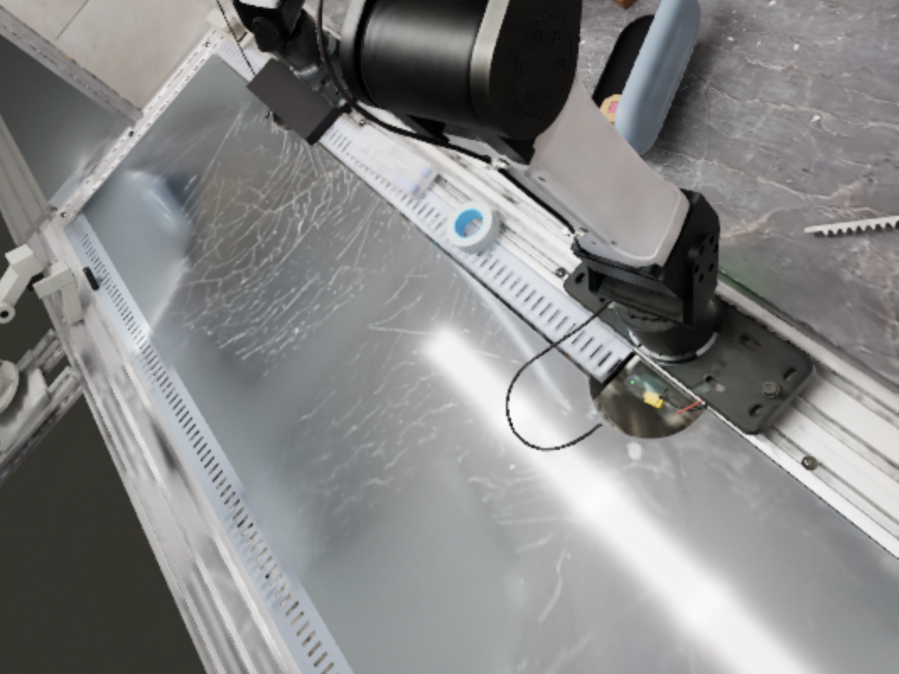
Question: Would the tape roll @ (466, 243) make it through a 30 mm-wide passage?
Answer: No.

